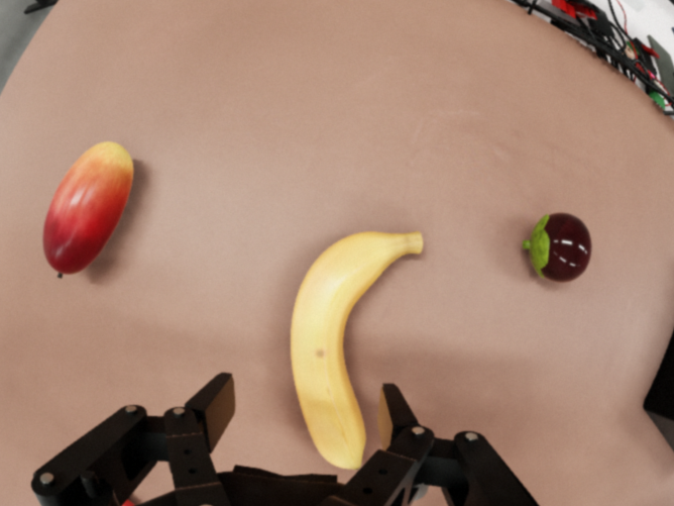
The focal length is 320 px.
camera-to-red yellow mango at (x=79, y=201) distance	18.8cm.
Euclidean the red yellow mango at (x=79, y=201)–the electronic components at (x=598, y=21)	68.4cm.
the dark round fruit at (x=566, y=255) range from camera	20.4cm.
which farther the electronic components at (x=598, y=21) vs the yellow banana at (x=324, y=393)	The electronic components.
